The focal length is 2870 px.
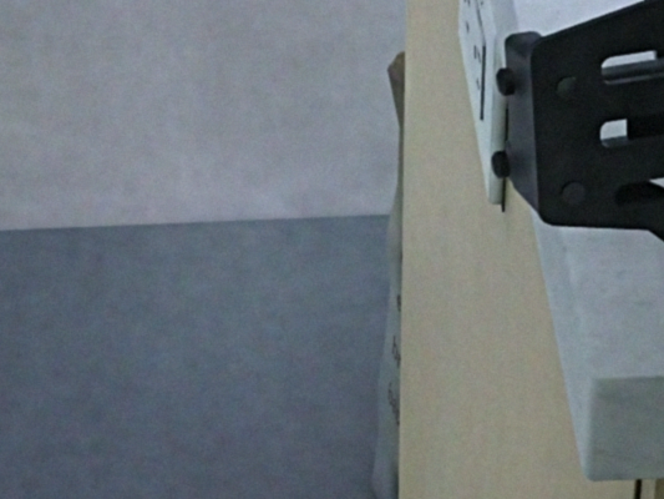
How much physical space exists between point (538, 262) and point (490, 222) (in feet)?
0.51

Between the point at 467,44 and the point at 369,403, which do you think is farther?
the point at 369,403

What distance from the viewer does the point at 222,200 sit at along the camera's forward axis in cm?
226.2

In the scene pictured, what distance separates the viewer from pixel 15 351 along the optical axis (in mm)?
2114

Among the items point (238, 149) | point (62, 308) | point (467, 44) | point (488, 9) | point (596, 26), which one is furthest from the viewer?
point (238, 149)

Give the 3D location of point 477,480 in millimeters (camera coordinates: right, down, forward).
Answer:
(62, 98, 1224)

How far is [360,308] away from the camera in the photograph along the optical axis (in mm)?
2152

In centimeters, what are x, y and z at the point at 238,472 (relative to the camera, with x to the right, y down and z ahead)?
(-6.5, 15.6, 200.9)

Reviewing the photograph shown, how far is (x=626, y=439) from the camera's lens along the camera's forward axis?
2.256 feet

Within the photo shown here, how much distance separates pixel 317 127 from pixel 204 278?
0.22 metres

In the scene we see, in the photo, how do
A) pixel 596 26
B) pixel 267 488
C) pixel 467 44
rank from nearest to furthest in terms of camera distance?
pixel 596 26 → pixel 467 44 → pixel 267 488

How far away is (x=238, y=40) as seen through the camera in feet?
8.01

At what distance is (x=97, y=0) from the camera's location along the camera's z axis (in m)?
2.49

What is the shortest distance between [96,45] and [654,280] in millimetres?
1762

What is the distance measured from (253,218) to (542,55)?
163.1 cm

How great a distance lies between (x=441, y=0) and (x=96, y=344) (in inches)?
34.20

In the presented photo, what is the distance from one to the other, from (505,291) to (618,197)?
0.45 metres

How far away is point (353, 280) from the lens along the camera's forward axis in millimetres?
2180

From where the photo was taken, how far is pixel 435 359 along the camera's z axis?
141.5cm

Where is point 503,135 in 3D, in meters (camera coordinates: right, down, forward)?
(0.063, -0.042, 1.049)

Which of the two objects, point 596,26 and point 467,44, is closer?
point 596,26

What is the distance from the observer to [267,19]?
246.7cm

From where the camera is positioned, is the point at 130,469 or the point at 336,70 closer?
the point at 130,469
